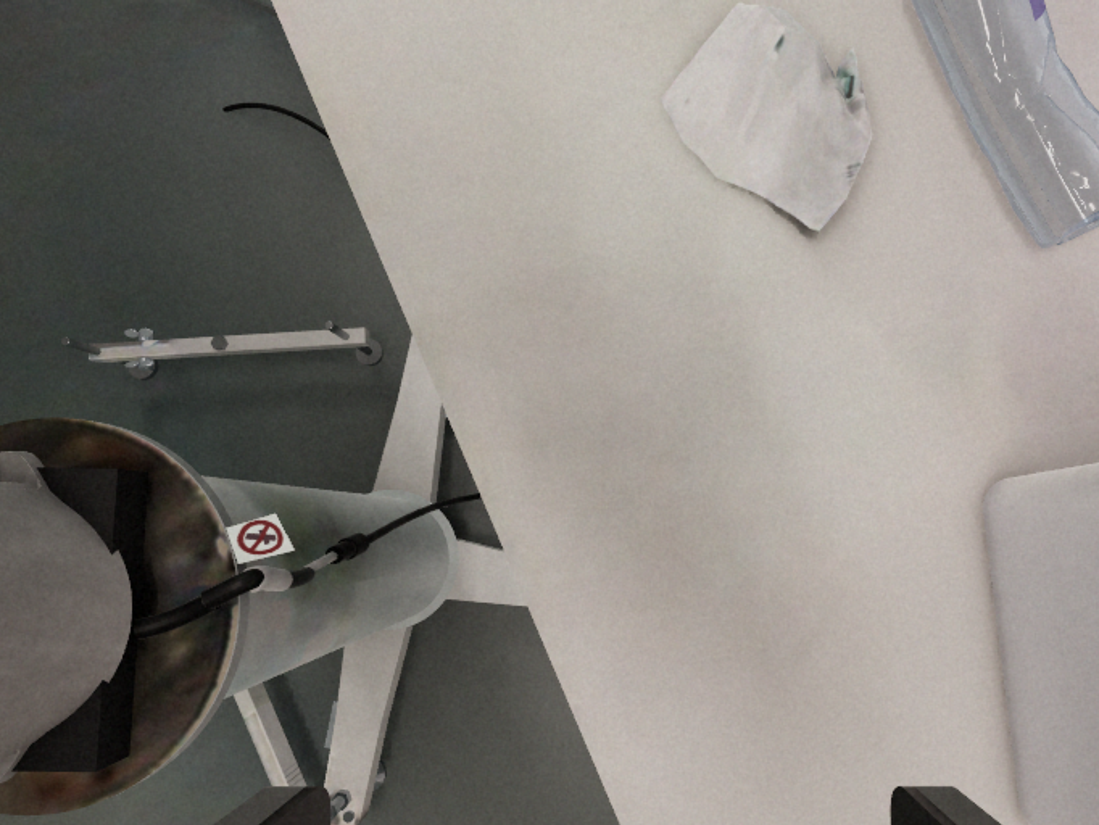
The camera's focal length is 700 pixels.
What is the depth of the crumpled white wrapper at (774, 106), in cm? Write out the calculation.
Actual span ≈ 12.2 cm
Edges: (691, 61), (865, 156)
Span in pixels = sqrt((865 - 691)^2 + (156 - 61)^2) = 198 px
Distance from the camera = focal length * actual span / span in pixels = 700 * 12.2 / 198 = 43.1 cm
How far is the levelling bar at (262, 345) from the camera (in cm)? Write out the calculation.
Actual span ≈ 43.3 cm
Edges: (88, 357), (372, 339)
Span in pixels = sqrt((372 - 88)^2 + (357 - 339)^2) = 285 px
Distance from the camera = focal length * actual span / span in pixels = 700 * 43.3 / 285 = 106.4 cm
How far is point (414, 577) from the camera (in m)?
0.88
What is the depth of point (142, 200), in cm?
120.6
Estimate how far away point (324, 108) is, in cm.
44.0
